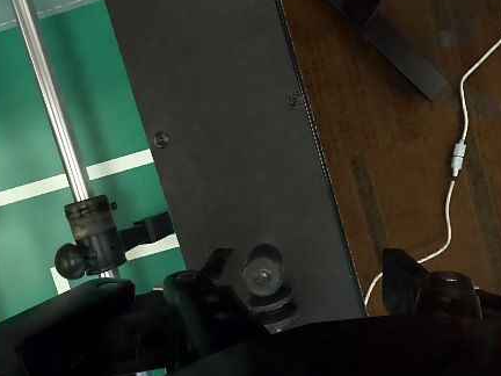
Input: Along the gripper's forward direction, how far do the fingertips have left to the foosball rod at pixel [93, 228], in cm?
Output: about 15.6 cm
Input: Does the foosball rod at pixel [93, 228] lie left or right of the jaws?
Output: left
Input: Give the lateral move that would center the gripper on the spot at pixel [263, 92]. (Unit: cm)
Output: left 2.3 cm
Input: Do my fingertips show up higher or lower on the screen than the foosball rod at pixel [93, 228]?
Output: lower
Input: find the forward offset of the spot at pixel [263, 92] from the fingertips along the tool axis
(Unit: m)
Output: about 0.124 m
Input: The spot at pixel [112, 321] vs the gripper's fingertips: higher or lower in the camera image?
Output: lower
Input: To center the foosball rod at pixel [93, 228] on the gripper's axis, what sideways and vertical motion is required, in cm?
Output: left 15.9 cm, down 1.3 cm
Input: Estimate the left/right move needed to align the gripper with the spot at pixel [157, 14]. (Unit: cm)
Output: left 9.6 cm
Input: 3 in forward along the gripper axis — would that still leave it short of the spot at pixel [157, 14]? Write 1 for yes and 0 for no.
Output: 1
